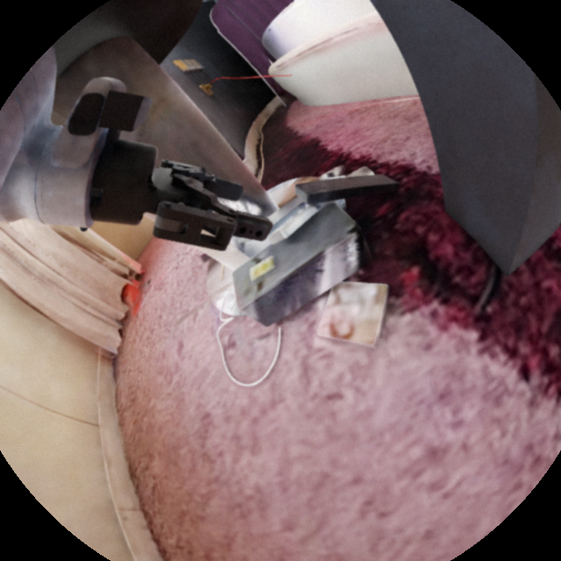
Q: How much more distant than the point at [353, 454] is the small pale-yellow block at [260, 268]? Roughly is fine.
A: 12 centimetres
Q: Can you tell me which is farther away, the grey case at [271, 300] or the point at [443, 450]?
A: the grey case at [271, 300]
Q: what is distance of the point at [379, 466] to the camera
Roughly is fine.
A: 17 centimetres
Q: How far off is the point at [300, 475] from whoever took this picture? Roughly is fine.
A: 21 centimetres
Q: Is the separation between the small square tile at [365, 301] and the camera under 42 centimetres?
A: yes
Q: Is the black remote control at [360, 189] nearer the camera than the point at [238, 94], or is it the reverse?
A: the black remote control at [360, 189]
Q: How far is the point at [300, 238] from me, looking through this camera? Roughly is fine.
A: 31 centimetres
